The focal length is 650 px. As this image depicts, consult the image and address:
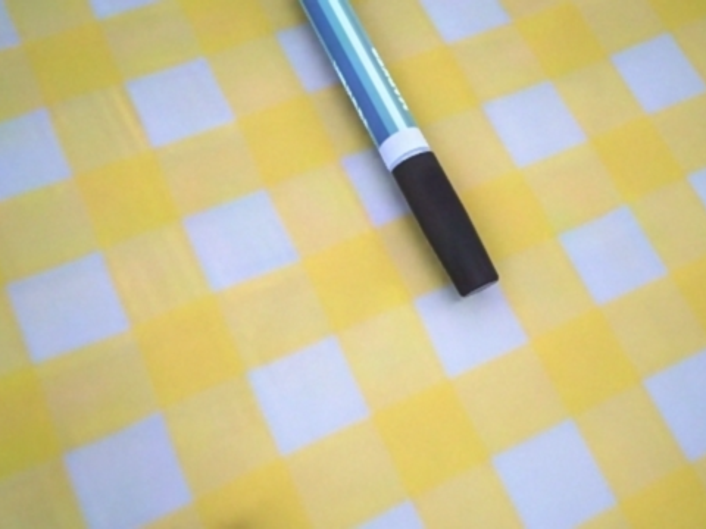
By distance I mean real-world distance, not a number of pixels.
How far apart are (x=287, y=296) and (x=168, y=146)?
2.58 inches

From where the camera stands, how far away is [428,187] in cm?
20.3

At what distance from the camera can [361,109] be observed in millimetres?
216

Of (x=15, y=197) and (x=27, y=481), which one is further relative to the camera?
(x=15, y=197)

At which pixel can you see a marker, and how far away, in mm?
(355, 53), 216 mm

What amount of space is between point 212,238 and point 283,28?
8.4 cm

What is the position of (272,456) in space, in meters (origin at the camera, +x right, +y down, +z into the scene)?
(-0.023, 0.056, 0.189)

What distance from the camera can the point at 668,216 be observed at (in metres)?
0.22

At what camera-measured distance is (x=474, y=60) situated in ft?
0.78

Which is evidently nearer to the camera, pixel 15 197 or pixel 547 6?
pixel 15 197

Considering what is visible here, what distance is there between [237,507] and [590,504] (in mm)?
103

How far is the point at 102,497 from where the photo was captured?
0.18m

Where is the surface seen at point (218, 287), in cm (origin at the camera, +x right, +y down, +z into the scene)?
(-4.2, 0.7, 20.4)

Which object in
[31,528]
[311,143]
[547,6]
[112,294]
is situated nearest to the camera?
[31,528]

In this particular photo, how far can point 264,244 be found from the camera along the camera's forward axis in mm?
210

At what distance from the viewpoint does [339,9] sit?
22.1cm

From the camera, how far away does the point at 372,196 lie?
0.22 meters

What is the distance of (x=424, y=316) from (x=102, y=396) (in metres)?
0.10
